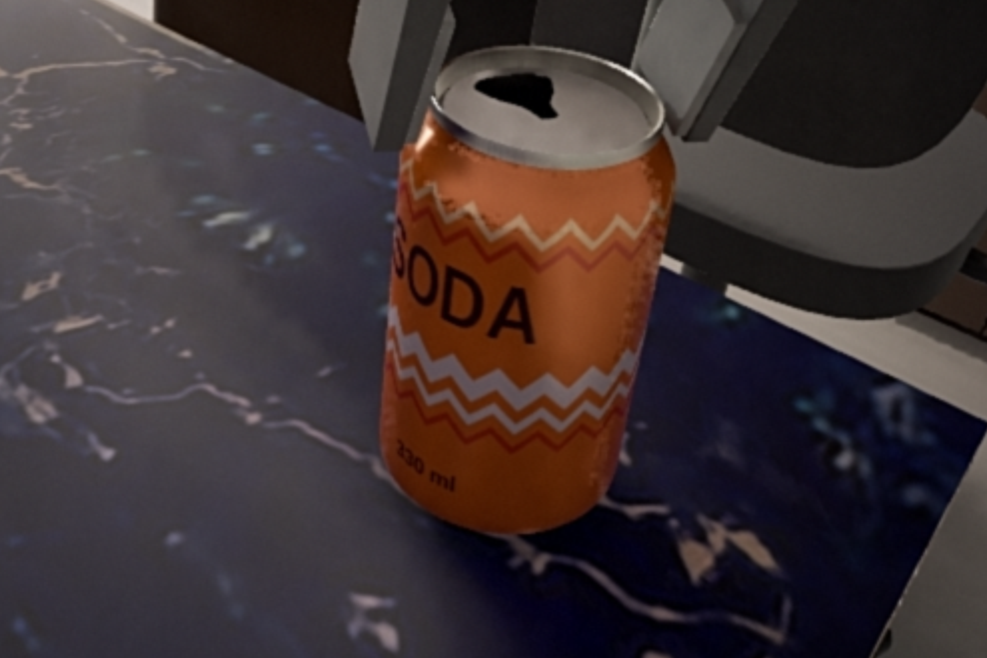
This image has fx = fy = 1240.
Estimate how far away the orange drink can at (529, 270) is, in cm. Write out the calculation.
Physical size ≈ 12.3 cm
Opposite edges: (510, 533), (546, 48)
Size in pixels = √((546 − 510)² + (533 − 48)²) = 486 px
Distance from the camera = focal length × physical size / size in pixels = 1240 × 12.3 / 486 = 31.4 cm
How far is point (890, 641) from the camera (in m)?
1.26
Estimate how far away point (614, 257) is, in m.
0.28
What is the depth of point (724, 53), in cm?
27.0
